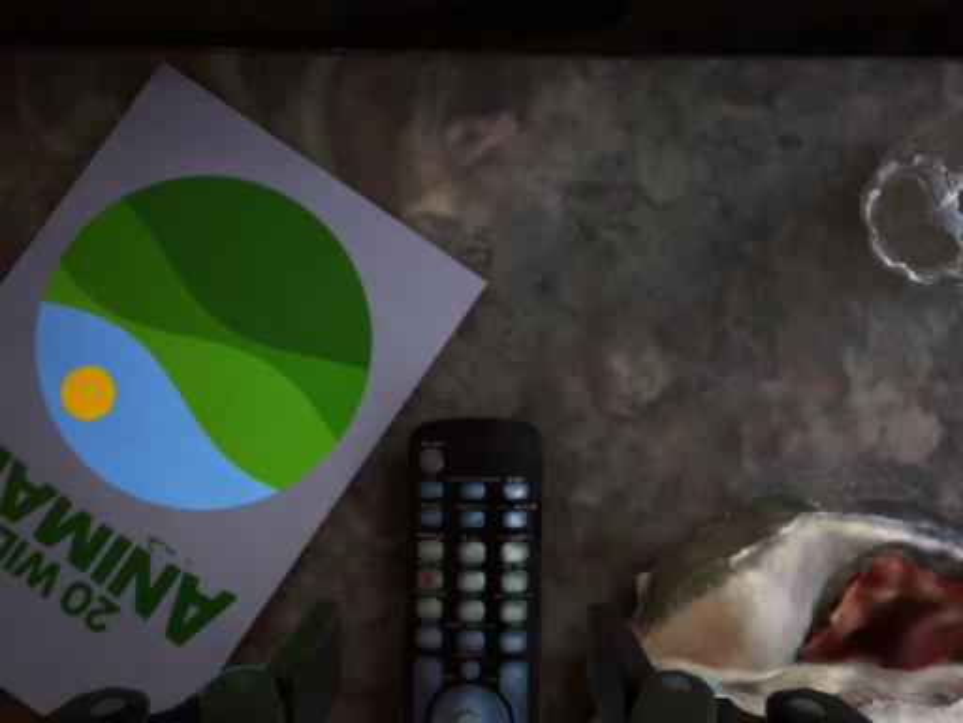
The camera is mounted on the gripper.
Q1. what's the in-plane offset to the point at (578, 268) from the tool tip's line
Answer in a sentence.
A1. You'd go 42 mm right and 110 mm up.

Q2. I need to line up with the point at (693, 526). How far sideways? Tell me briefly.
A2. Best guess: 86 mm right.

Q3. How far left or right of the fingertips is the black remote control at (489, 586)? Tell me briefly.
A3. About 7 mm right, I think.

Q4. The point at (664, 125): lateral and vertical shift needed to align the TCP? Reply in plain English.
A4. 77 mm right and 167 mm up to line up with the point at (664, 125).

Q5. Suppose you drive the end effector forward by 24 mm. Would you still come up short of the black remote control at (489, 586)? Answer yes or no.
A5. yes

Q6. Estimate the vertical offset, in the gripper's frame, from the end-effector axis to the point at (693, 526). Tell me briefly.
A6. Looks like 10 mm up.

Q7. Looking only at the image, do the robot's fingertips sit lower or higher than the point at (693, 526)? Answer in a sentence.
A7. The robot's fingertips are lower in the image.

